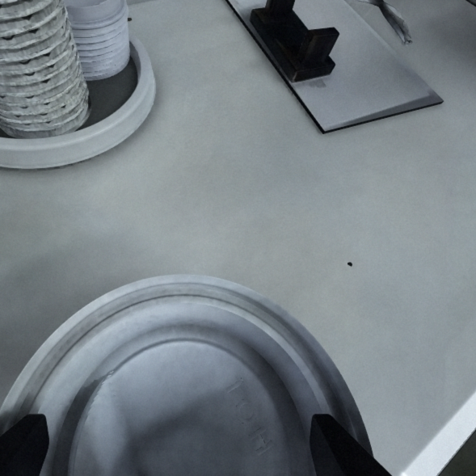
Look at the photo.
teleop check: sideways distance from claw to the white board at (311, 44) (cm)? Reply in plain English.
The left/right gap between the gripper fingers and the white board measures 13.3 centimetres right.
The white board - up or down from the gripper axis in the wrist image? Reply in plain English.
Aiming the end effector at the white board requires, in the camera image, a move up.
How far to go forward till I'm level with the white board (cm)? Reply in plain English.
Projected onto the approach axis, the distance from the fingertips to the white board comes to 34.8 centimetres.
